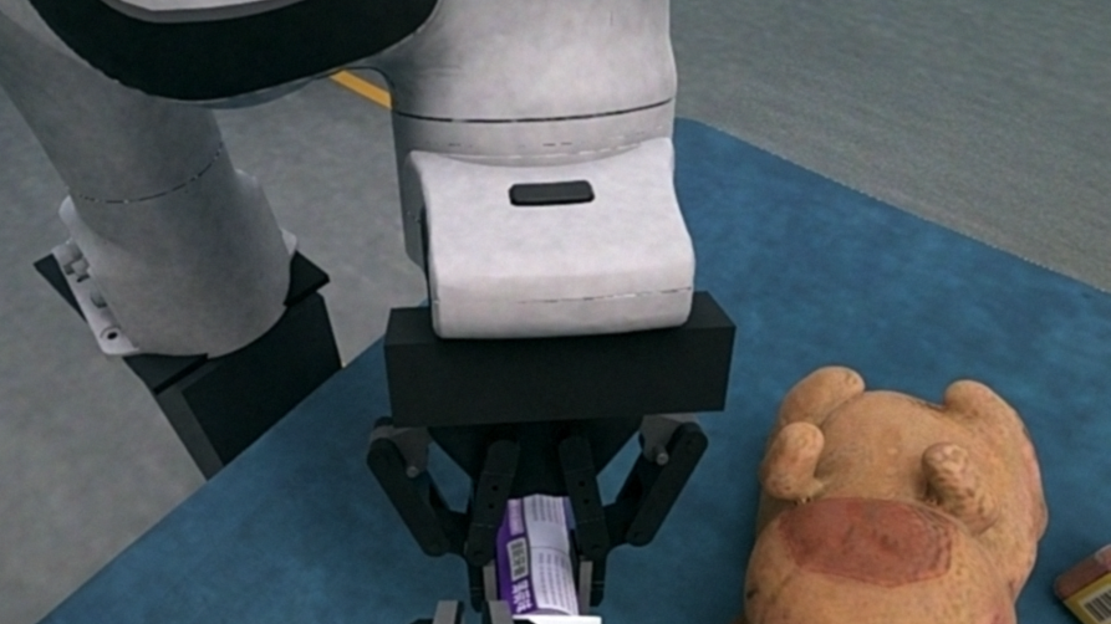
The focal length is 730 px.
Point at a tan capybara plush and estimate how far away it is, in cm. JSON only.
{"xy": [916, 605], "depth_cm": 29.7}
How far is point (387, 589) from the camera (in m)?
0.460
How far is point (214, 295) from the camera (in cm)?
54.6
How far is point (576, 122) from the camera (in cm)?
19.2
